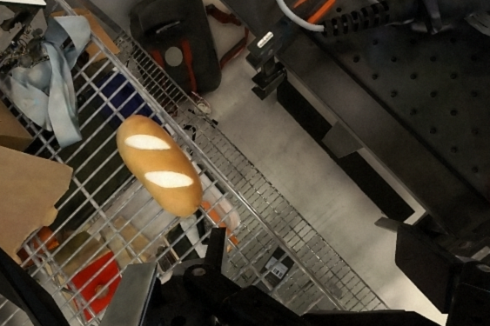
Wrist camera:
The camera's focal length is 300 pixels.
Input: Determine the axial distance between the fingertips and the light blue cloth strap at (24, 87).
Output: 261 mm
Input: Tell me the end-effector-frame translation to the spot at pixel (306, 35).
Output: right by 35 mm, up by 141 mm, forward by 189 mm
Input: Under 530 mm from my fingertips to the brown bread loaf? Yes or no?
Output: yes
